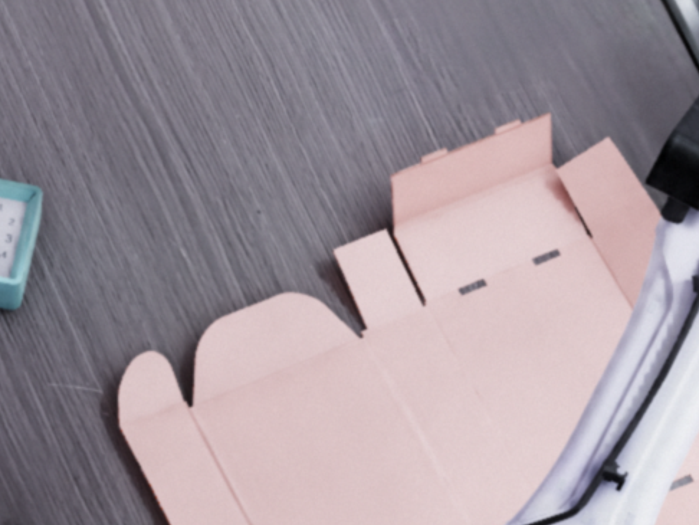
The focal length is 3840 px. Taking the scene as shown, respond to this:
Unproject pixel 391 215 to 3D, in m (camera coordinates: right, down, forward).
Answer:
(0.023, -0.025, 2.048)

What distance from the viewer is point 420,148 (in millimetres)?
2069

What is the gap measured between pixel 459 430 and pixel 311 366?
0.084 m

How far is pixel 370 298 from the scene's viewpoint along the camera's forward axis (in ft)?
6.611

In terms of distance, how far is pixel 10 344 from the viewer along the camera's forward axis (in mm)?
1989

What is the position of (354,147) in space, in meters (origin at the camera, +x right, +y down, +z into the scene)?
(0.003, -0.062, 2.065)

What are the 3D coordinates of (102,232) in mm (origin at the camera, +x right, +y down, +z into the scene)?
(-130, -16, 2025)

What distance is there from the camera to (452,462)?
1980mm

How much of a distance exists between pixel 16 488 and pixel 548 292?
304 millimetres

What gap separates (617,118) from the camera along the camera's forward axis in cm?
209.0

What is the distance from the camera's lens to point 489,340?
2.016m

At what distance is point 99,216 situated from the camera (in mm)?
2029

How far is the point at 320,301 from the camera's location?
6.576ft

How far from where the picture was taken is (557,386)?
2008 mm
